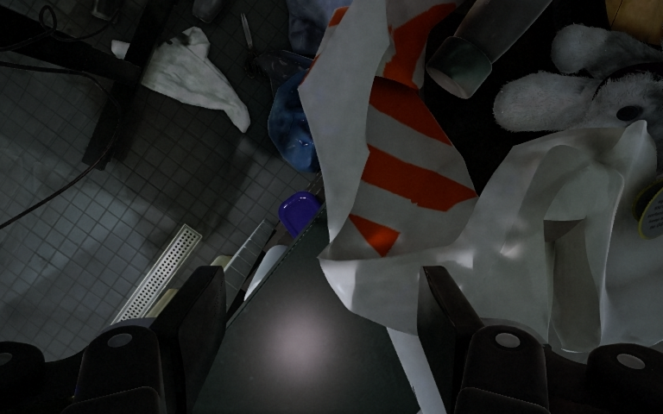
- Should the hand be moved left or right to match up with the point at (531, 177)?
- Right.
- You're looking through the wrist camera. How would you move to aim straight at the point at (346, 335) (centimeters)?
- 1.8 centimetres right, 17.1 centimetres down.
- How far does the hand need to go straight ahead to be even with the point at (236, 410) (centimeters)?
- 24.6 centimetres.
- The point at (531, 177) — how far ahead of the fingertips along the approach axis (centimeters)?
- 3.9 centimetres.
